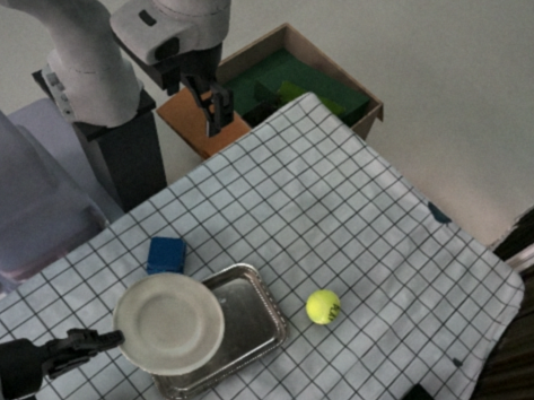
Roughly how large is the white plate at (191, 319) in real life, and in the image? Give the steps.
Physical size ≈ 18.1 cm
Edge pixels: (112, 323), (224, 323)
Size in the image = 224 - 112 = 112 px
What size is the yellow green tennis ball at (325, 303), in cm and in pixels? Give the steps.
Physical size ≈ 6.6 cm
Edge pixels: (311, 318), (335, 294)
Size in the image = sqrt((335 - 311)^2 + (318 - 294)^2) = 34 px
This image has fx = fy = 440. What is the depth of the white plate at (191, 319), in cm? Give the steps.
Depth = focal length * physical size / size in the image = 440 * 18.1 / 112 = 71.1 cm
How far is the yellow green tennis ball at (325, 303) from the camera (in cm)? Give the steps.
Depth = focal length * physical size / size in the image = 440 * 6.6 / 34 = 85.4 cm
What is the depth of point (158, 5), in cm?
46.7
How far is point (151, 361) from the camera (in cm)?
69.8
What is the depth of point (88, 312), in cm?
80.6
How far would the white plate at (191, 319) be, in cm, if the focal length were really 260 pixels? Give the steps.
Depth = focal length * physical size / size in the image = 260 * 18.1 / 112 = 42.0 cm
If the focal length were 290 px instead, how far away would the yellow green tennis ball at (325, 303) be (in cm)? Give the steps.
Depth = focal length * physical size / size in the image = 290 * 6.6 / 34 = 56.3 cm
